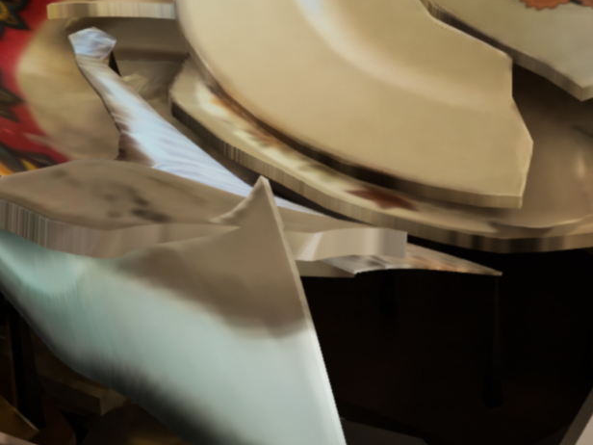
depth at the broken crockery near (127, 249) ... 0.52 meters
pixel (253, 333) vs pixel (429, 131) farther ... pixel (429, 131)
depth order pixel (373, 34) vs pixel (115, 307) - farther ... pixel (373, 34)
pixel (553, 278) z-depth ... 0.65 meters
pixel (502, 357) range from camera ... 0.62 meters
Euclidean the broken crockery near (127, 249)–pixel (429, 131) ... 0.13 meters
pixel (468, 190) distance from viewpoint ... 0.60 meters
